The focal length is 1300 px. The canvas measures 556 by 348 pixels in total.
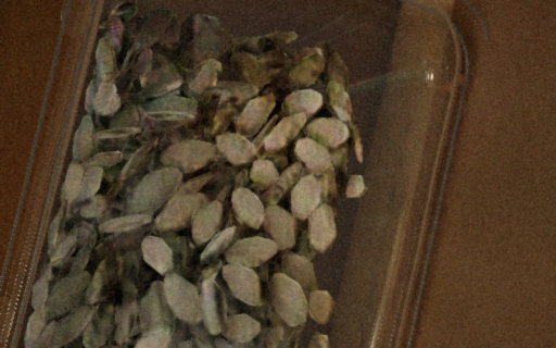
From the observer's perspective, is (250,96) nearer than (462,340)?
No

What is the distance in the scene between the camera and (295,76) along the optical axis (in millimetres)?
479

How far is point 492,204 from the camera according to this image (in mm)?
437

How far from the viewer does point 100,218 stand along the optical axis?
0.461m

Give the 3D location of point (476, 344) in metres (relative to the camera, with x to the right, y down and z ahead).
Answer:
(0.065, 0.055, 0.426)

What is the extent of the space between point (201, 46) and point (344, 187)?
0.075m

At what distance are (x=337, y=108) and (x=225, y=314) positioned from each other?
0.089 meters

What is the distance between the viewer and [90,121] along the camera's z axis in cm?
46.9

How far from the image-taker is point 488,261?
1.415 feet

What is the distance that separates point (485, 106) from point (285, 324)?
10.8 cm

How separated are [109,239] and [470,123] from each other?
135 millimetres

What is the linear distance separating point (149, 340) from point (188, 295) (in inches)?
0.82

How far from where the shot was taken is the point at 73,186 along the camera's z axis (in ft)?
1.516

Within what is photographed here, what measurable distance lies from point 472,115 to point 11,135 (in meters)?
0.168

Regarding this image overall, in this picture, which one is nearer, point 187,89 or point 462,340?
point 462,340

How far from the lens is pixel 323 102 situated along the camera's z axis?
1.616 feet

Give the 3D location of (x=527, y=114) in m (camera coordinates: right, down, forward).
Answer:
(0.083, -0.020, 0.433)

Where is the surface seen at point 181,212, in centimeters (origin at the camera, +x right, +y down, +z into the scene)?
(-3.4, 1.4, 45.9)

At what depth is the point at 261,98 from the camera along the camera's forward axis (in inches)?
18.58

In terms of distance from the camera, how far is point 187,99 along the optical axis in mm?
470

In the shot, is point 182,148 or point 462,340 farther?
point 182,148
